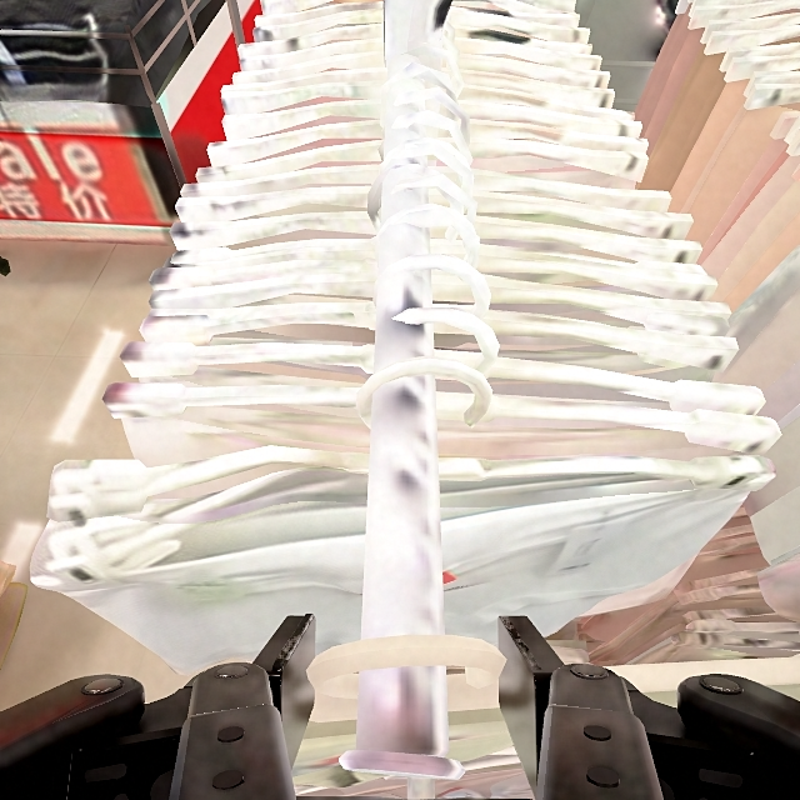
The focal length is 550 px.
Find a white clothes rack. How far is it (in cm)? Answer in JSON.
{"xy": [409, 601], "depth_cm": 12.2}
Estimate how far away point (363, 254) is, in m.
0.270
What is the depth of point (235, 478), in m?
0.271
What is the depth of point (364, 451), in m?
0.246
